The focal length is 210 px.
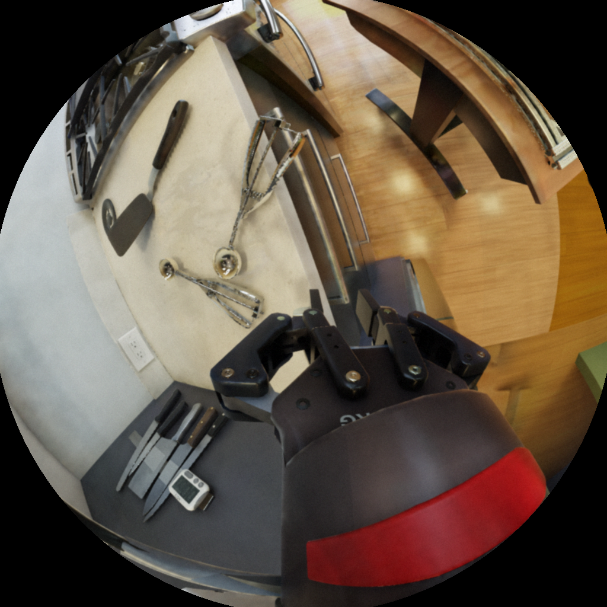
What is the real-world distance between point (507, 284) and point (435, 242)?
530 mm

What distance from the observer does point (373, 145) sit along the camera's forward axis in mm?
803

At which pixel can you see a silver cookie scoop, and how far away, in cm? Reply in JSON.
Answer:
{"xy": [165, 270], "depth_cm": 32.5}

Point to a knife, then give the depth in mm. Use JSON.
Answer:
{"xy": [184, 407], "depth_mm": 467}

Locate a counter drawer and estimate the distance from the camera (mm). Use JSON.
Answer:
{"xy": [328, 179], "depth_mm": 389}

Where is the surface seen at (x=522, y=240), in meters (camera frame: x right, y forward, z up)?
(1.173, 0.680, 0.338)

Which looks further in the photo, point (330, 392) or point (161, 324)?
point (161, 324)

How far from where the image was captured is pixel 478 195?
708mm

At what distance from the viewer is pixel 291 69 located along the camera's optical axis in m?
0.28

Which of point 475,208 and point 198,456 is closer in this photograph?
point 198,456

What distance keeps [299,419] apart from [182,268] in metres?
0.36

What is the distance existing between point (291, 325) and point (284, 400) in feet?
0.17

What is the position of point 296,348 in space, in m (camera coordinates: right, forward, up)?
(-0.004, 0.123, -0.026)

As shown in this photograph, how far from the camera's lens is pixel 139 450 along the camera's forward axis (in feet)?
1.11

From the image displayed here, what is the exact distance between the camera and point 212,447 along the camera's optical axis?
1.114 feet

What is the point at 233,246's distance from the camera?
9.67 inches

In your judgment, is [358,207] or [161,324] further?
[358,207]

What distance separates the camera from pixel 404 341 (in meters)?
0.09

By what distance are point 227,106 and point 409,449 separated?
333 millimetres

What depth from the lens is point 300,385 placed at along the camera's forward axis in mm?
76
